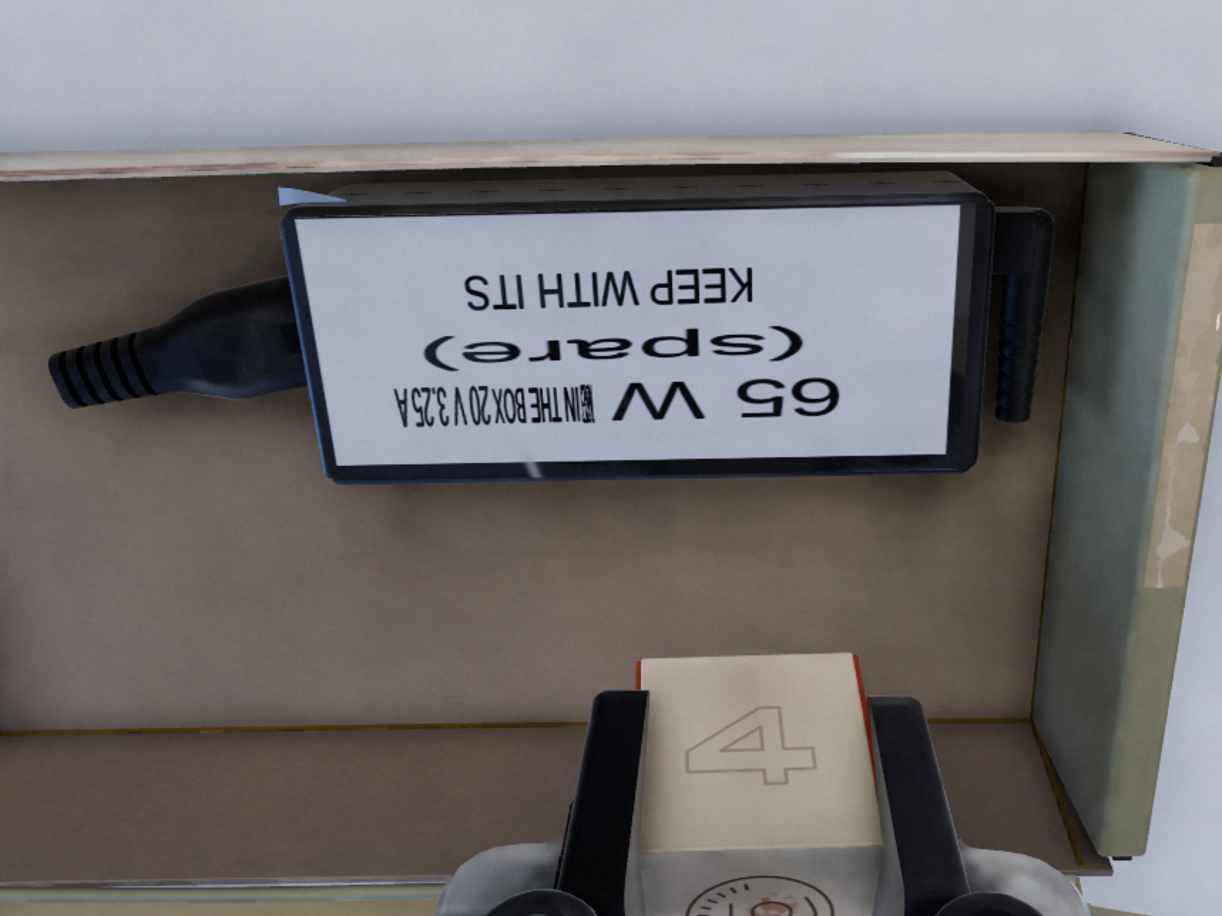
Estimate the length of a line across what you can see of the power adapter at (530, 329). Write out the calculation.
Real size ≈ 15.4 cm
Edge pixels: (111, 337), (1042, 320)
Size in pixels = √((1042 - 111)² + (337 - 320)²) = 931 px
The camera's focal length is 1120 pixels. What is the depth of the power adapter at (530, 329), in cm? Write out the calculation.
Distance from the camera = focal length · real size / size in pixels = 1120 · 15.4 / 931 = 18.5 cm
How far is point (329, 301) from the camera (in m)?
0.171
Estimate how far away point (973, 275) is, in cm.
16.9
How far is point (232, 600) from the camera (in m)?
0.224
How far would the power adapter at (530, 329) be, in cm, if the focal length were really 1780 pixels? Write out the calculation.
Distance from the camera = focal length · real size / size in pixels = 1780 · 15.4 / 931 = 29.4 cm
